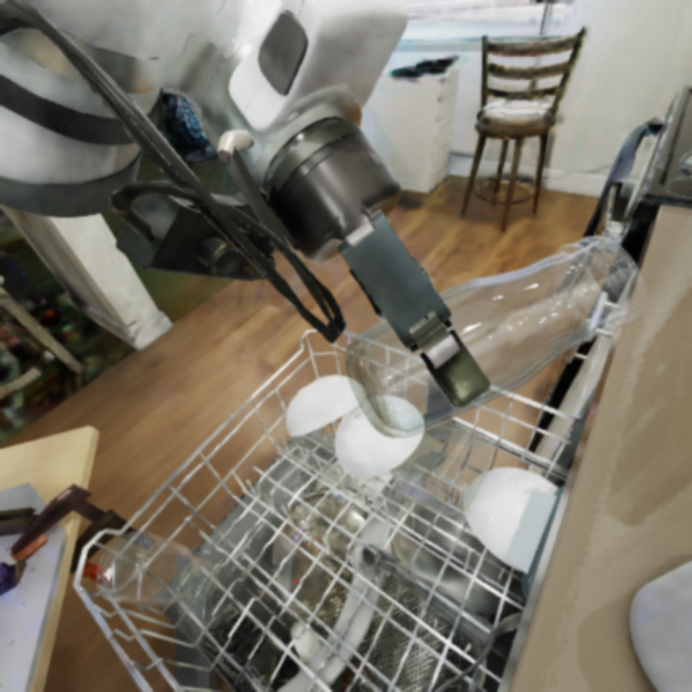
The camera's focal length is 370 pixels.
[request] Tell me the distance between the bowl at (323, 402) and the clear glass container at (164, 568).
[reply] roughly 316 millimetres
[request] Which has more distance from the camera: the bowl at (323, 402) or the clear glass container at (164, 568)?
[reply] The farther one is the bowl.
[request] Which is farther away in this picture, the spot at pixel (208, 218) or the spot at pixel (307, 193)?
[reply] The spot at pixel (307, 193) is further away.
[request] How far away from the viewer does the spot at pixel (80, 6) sit?
[reply] 142 millimetres, roughly.
[request] Depth of the spot at pixel (46, 60) from the viewer?
[reply] Roughly 154 millimetres from the viewpoint.
[request] depth check: the spot at pixel (560, 560) vs the spot at pixel (341, 142), which is farther
[reply] I think the spot at pixel (560, 560).
[request] The spot at pixel (152, 452) — depth?
[reply] Roughly 1428 millimetres from the viewpoint.
